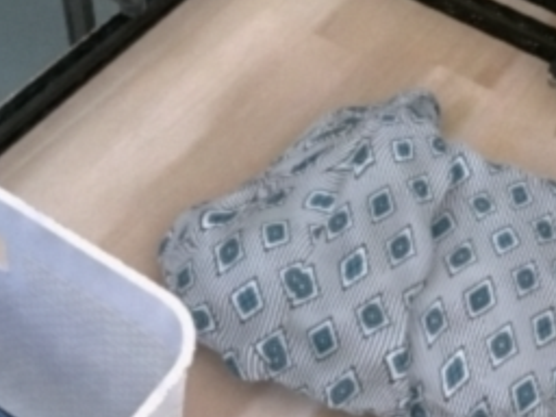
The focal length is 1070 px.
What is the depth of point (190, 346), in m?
0.387
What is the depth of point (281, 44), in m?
0.811
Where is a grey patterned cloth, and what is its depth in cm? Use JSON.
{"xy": [424, 307], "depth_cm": 57.4}
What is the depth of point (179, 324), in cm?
39.5
